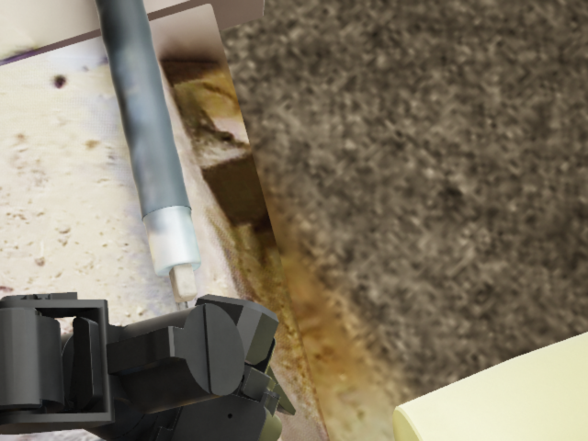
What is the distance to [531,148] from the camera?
2258 millimetres

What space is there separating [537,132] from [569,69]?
0.074 metres

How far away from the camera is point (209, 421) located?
145.2cm

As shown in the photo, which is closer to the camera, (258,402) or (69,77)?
(258,402)

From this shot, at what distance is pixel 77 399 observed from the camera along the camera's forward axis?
4.555 ft

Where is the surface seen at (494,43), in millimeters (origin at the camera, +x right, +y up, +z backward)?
(200, 176, -2287)

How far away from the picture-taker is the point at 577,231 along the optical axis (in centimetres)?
223.5

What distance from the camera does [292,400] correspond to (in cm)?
182.8

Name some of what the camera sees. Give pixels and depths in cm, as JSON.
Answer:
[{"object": "long dark tool handle", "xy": [148, 132], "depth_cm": 184.5}]

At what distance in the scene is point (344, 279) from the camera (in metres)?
2.221

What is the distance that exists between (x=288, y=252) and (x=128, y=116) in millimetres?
409

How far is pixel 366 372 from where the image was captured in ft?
7.210

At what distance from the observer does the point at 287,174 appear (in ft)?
7.364

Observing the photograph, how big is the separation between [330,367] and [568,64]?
388mm

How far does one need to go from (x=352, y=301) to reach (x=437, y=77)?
243mm

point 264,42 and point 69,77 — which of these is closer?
point 69,77

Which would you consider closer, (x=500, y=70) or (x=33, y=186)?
(x=33, y=186)

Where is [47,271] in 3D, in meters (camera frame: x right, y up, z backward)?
(-0.199, -0.041, -1.851)
